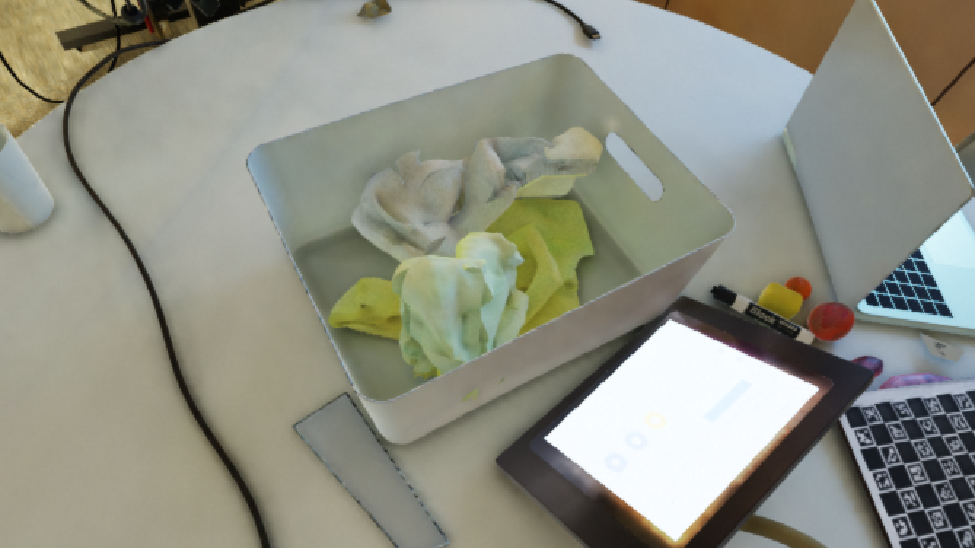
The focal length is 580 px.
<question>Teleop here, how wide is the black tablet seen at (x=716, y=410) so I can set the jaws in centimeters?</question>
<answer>20.1 cm</answer>
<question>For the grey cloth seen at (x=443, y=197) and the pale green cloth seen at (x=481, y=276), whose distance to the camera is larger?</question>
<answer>the grey cloth</answer>
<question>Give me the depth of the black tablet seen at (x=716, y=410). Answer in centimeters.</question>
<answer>53.4 cm</answer>
